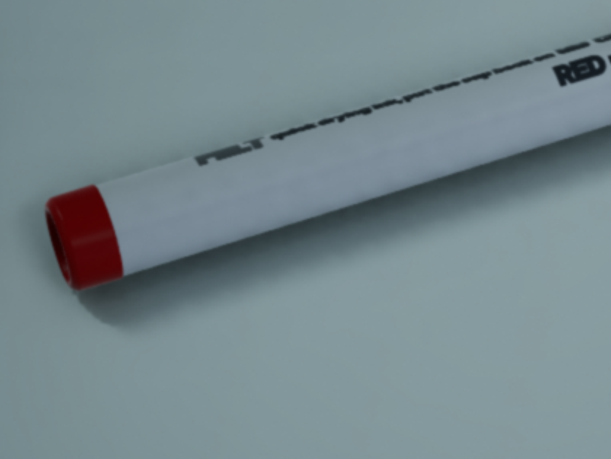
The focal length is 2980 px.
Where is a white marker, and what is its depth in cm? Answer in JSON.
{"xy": [230, 179], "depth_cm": 40.2}
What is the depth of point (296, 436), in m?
0.385
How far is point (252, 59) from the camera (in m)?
0.437
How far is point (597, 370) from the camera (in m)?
0.392
